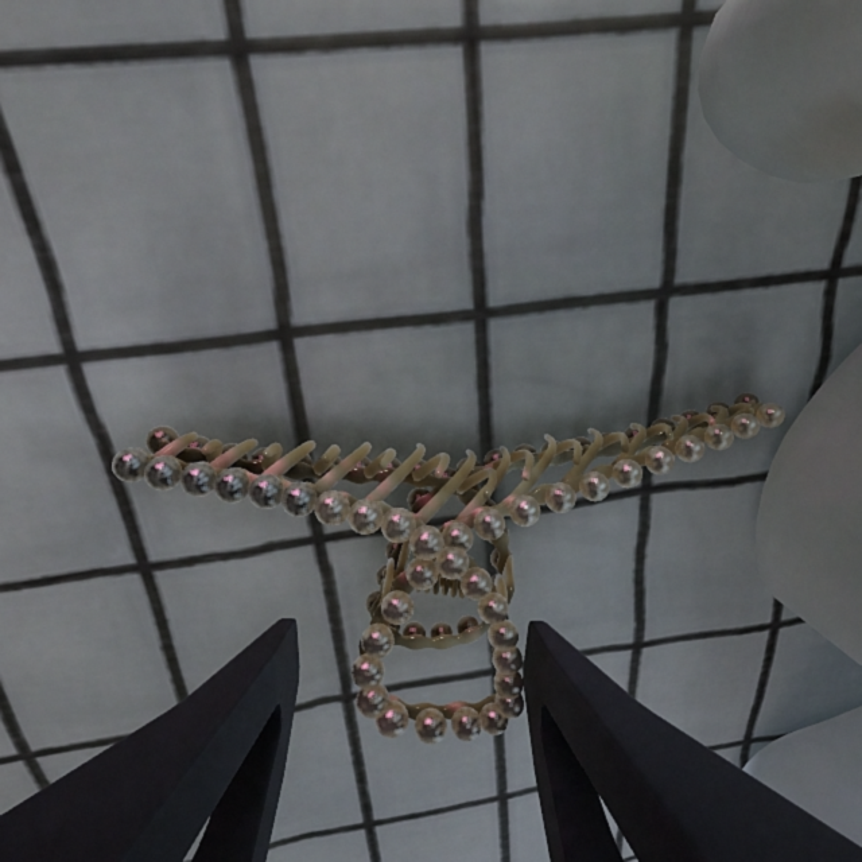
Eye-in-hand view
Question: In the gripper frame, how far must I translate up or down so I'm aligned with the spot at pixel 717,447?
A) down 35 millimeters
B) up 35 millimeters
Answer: B

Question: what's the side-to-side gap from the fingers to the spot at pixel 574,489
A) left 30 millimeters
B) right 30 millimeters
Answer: B

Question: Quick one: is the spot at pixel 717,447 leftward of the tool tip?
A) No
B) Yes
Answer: A

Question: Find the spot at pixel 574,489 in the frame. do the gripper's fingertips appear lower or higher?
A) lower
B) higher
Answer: A

